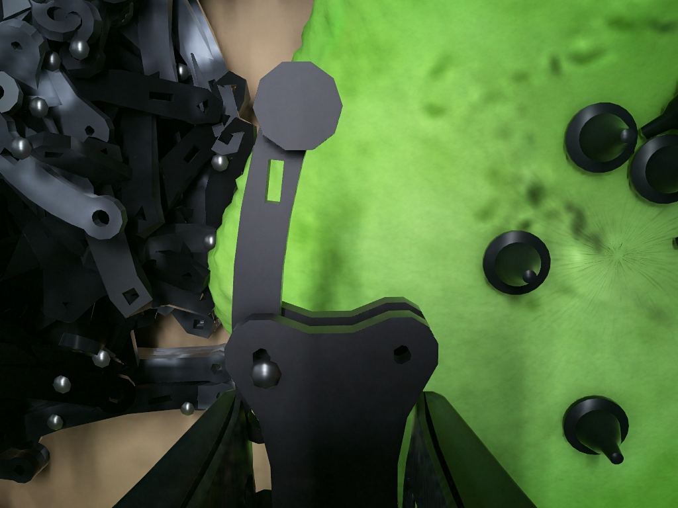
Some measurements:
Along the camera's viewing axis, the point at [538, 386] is 143mm out.
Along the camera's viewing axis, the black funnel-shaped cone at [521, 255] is 127mm out.
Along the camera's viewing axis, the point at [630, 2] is 123mm out.
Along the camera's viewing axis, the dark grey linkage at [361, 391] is 76mm out.
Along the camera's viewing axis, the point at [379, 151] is 134mm out.
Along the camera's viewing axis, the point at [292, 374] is 75mm out.
